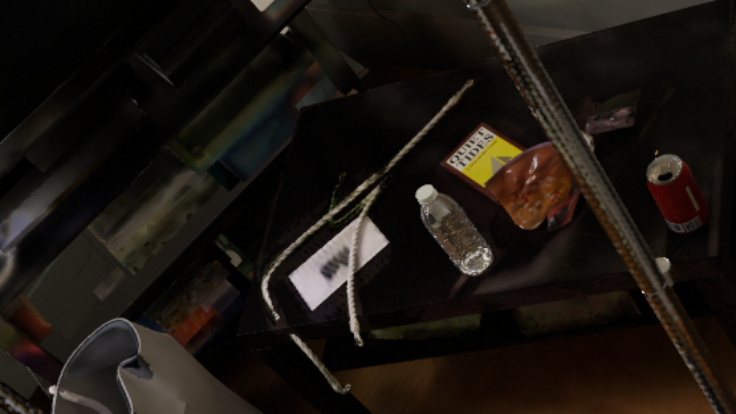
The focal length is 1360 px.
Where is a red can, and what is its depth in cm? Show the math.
Pixel: (688, 214)
Endpoints: (658, 156), (695, 230)
Span in pixels = √((695 − 658)² + (230 − 156)²) = 83 px
Physical span ≈ 13.0 cm
Depth = focal length × physical span ÷ span in pixels = 1360 × 13.0 ÷ 83 = 213.0 cm
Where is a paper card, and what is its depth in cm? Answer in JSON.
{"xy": [317, 284], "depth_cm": 243.4}
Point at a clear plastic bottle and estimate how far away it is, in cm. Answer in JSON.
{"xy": [447, 231], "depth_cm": 217.5}
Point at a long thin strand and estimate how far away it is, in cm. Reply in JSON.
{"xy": [402, 153], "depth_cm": 250.9}
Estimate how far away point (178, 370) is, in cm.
267.1
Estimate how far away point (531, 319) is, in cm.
245.9
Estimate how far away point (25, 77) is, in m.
2.709
